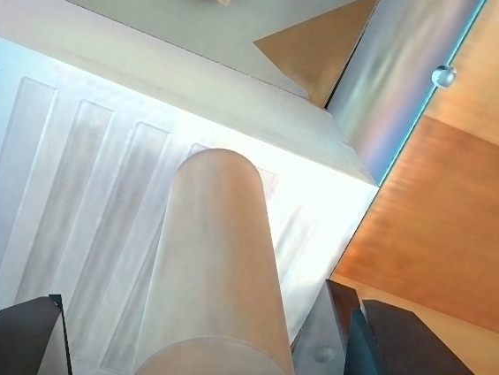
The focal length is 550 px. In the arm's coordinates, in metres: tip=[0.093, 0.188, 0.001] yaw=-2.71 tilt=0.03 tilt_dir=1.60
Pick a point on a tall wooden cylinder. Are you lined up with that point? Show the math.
Tall wooden cylinder: pixel (223, 208)
Where the gripper would land: (213, 199)
Offset right in the picture ≈ 0.003 m
Offset up in the picture ≈ 0.018 m
Picture right, in the arm's axes = (cos(yaw), sin(yaw)) = (cos(-2.71), sin(-2.71)) = (-0.908, -0.418)
Picture up, in the arm's axes = (-sin(yaw), cos(yaw)) = (0.418, -0.908)
Move = offset right × picture right + offset up × picture up = 0.003 × (-0.908, -0.418) + 0.018 × (0.418, -0.908) = (0.005, -0.018) m
Target = tip + move = (0.093, 0.188) + (0.005, -0.018) = (0.098, 0.170) m
Length of the move = √(0.005² + (-0.018)²) = 0.019 m
Lined up (within 0.02 m)? 0.019 < 0.02, so yes
